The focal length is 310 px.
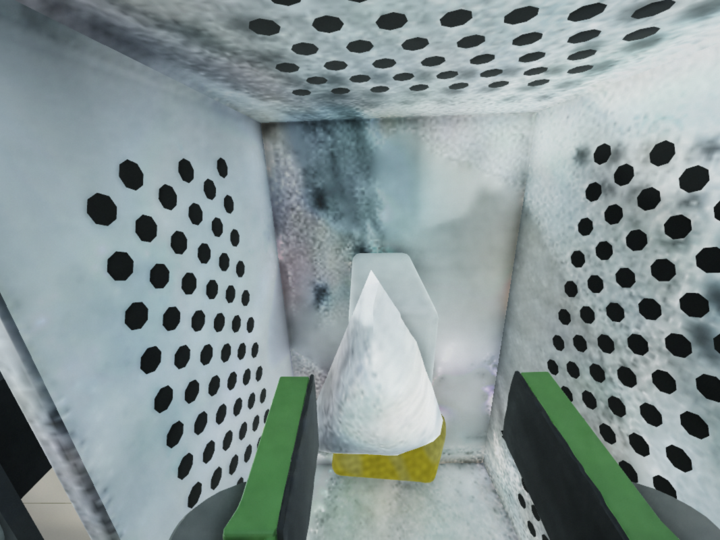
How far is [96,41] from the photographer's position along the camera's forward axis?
6.2cm

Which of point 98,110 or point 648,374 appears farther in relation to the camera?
point 648,374

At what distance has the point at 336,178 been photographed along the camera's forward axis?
0.150m

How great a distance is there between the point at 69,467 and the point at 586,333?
0.528 feet

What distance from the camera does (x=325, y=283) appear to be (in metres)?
0.169

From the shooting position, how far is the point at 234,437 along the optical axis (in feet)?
0.400

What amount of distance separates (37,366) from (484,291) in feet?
0.567

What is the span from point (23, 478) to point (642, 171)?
0.497m

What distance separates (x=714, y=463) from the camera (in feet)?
0.273

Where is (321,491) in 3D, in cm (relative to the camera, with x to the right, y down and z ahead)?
(-2.6, 14.7, 20.3)

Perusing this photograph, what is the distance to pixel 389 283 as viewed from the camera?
0.120 metres

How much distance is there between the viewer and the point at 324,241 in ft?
0.528

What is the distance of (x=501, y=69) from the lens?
89mm

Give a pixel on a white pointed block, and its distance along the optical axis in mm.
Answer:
(369,403), 88 mm

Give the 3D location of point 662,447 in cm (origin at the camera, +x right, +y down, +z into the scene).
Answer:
(9.4, 5.5, 9.6)

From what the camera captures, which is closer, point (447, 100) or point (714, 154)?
point (714, 154)

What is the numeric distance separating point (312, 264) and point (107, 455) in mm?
111
